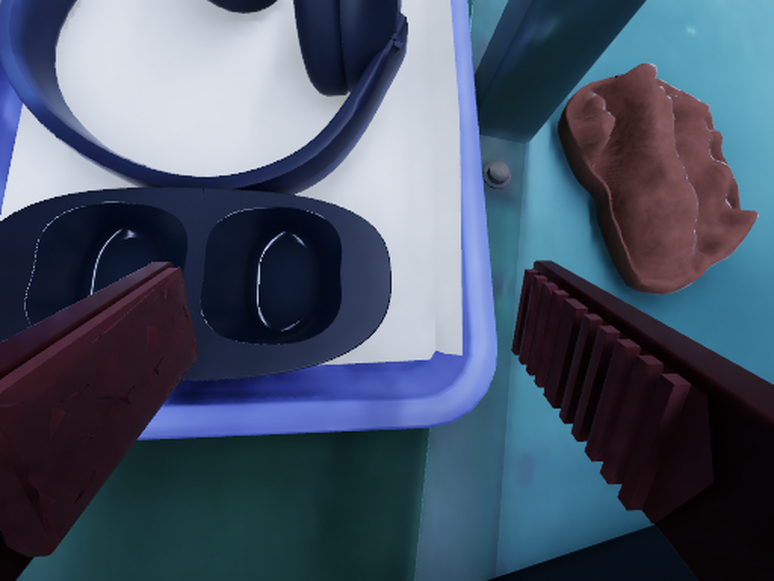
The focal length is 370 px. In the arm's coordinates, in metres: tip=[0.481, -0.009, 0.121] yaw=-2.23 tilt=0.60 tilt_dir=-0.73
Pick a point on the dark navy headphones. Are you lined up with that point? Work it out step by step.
Dark navy headphones: pixel (349, 44)
Where the gripper would land if lowered straight down: (352, 339)
Offset right in the image ≈ -0.001 m
Offset up in the image ≈ 0.132 m
Image right, in the arm's axes = (cos(yaw), sin(yaw)) = (cos(-2.23), sin(-2.23)) = (-0.612, -0.790)
Image up, in the arm's axes = (-sin(yaw), cos(yaw)) = (0.790, -0.612)
Move = offset right × image right + offset up × image up = -0.001 × (-0.612, -0.790) + 0.132 × (0.790, -0.612) = (0.105, -0.080) m
Target = tip + move = (0.481, -0.009) + (0.105, -0.080) = (0.586, -0.089) m
Length of the move = √(0.105² + (-0.080)²) = 0.132 m
Lined up (within 0.02 m)? 0.132 ≥ 0.02, so no
